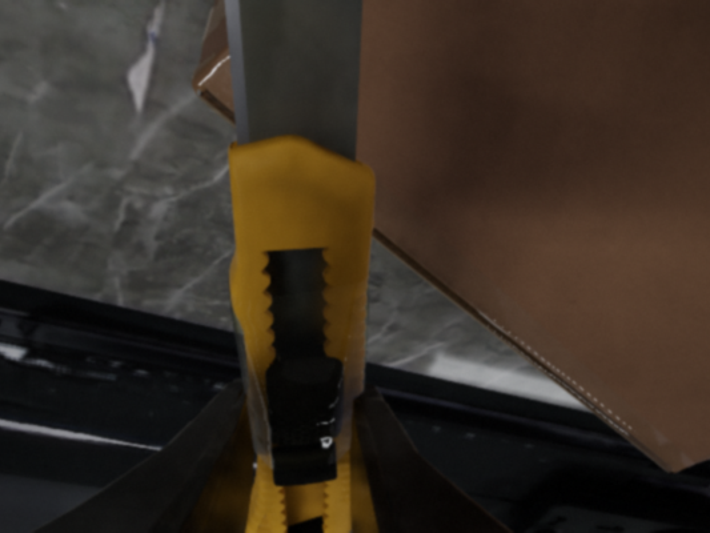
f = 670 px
Operator: So is the surface at (684, 323) further from the camera than 42 cm, would you say? Reply YES or NO.
Robot: NO
Operator: How far is the surface at (28, 240) away from the surface at (88, 255)? Use cm. Answer in a sentence.
Robot: The estimated distance from the surface at (88, 255) to the surface at (28, 240) is 2.4 cm.
Operator: Could you tell me how far apart the surface at (430, 83) and the surface at (600, 16) really are? Use cm. Answer in a sentence.
Robot: The direct distance between the surface at (430, 83) and the surface at (600, 16) works out to 4.0 cm.
Operator: What's the camera's distance to the surface at (600, 16)? Use cm. Answer in a sentence.
Robot: From where the picture was taken, the surface at (600, 16) is about 15.2 cm away.
